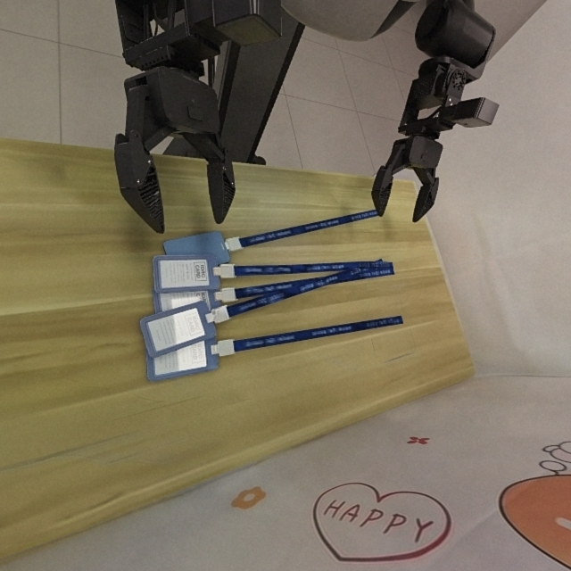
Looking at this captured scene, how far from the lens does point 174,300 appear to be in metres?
0.461

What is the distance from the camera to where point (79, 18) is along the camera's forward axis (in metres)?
1.347

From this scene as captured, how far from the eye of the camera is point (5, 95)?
44.18 inches

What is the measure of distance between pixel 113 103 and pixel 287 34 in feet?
3.861

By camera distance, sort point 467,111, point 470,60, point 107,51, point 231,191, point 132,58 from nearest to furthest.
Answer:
point 132,58 → point 231,191 → point 467,111 → point 470,60 → point 107,51

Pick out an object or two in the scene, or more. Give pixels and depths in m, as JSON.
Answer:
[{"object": "blue badge holder", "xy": [200, 265], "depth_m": 0.489}, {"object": "blue lanyard", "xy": [287, 285], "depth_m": 0.556}]

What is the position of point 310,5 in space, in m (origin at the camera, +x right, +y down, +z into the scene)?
(0.031, -0.348, 0.330)

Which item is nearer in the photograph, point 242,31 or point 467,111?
point 242,31

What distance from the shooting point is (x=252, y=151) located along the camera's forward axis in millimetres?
877

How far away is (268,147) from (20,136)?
3.716ft

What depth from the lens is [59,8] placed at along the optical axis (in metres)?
1.319

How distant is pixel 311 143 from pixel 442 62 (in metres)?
1.394

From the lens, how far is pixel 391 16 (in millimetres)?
362

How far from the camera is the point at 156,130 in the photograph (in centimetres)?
27.4

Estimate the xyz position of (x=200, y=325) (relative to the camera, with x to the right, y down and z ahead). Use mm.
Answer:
(-148, 69, 462)

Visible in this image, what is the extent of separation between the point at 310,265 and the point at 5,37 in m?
1.782

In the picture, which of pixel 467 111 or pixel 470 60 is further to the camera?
pixel 470 60

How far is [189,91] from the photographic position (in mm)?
276
